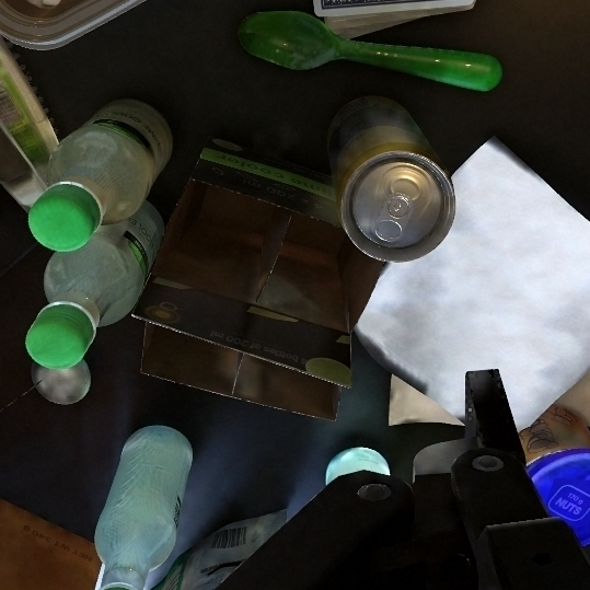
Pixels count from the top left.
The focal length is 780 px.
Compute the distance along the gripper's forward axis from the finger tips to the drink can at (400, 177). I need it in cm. Estimated 21.1 centimetres.
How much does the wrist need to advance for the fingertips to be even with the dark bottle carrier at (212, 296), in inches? Something like 9.2 inches.
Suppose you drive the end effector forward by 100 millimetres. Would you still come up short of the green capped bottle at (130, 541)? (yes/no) Yes
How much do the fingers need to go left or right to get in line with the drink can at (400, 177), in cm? My estimate is 2.8 centimetres to the left.
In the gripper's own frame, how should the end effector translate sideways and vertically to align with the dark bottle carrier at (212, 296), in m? The gripper should go 0.124 metres to the left and 0.047 metres down.
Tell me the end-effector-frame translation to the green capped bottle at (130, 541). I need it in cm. In the end effector's own frame, reaching the green capped bottle at (130, 541) takes a move of 18.8 centimetres to the left, 20.4 centimetres down and 25.0 centimetres forward.
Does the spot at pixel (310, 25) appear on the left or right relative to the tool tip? Going by the photo, left.
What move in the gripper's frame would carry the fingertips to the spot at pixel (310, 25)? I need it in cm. Using the gripper's own axes, the move from the fingertips to the spot at pixel (310, 25) is 7.8 centimetres to the left, 8.6 centimetres up and 33.9 centimetres forward.
